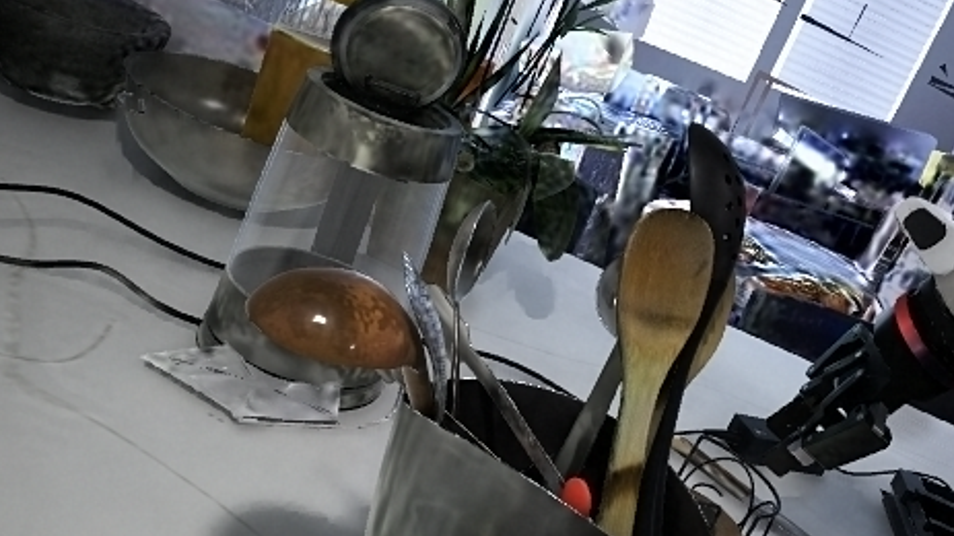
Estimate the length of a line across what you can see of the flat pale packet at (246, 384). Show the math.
True size ~ 14.1 cm
Opposite edges: (158, 352), (337, 418)
Apparent size = sqrt((337 - 158)**2 + (418 - 352)**2) = 191 px
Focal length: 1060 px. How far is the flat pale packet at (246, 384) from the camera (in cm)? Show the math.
Distance = focal length * true size / apparent size = 1060 * 14.1 / 191 = 78.3 cm
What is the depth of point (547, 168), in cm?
105.0
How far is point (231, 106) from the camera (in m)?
1.255
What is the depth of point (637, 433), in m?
0.595
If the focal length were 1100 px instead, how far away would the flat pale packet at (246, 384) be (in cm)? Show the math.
Distance = focal length * true size / apparent size = 1100 * 14.1 / 191 = 81.2 cm
